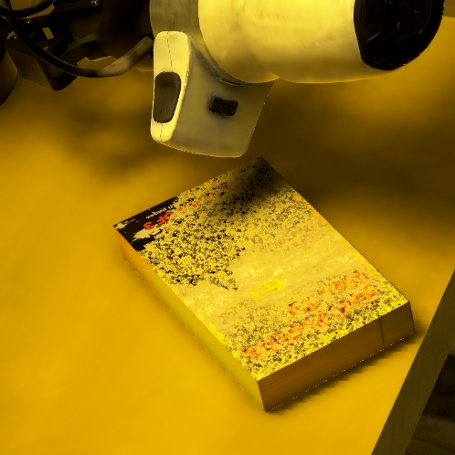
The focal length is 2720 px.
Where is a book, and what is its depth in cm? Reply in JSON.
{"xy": [302, 282], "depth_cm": 164.4}
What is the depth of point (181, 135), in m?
1.63
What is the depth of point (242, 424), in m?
1.61
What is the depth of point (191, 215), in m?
1.70
